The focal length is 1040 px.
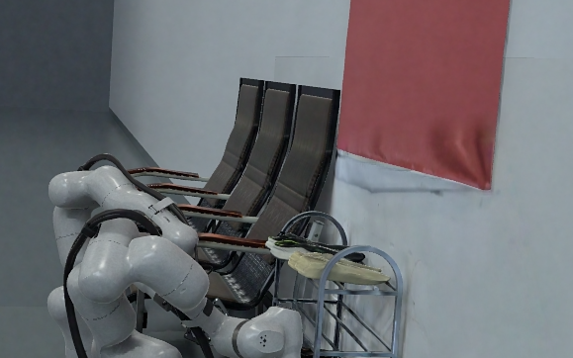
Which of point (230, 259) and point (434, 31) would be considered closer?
point (434, 31)

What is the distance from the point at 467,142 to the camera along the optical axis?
88.78 inches

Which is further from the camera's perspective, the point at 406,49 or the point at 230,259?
the point at 230,259

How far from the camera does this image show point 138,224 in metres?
4.600

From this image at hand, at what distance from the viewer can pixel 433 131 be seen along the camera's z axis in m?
2.457

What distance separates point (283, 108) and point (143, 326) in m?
1.166

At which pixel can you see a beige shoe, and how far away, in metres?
[353, 273], 2.663 metres

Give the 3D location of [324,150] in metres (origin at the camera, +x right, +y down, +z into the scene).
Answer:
(0.122, -0.091, 3.365)

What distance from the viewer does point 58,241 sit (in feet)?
10.013

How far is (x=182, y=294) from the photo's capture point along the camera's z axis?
228.2cm

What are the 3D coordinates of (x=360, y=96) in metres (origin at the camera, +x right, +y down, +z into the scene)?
(0.218, -0.242, 3.047)

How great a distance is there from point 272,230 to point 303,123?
1.363 feet

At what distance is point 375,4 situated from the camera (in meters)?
2.958

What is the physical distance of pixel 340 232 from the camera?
123.48 inches

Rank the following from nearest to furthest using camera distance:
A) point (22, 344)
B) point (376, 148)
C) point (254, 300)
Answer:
point (376, 148) < point (254, 300) < point (22, 344)

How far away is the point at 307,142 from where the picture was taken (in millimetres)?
3593

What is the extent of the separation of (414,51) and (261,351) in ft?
2.771

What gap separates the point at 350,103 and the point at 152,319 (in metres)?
1.546
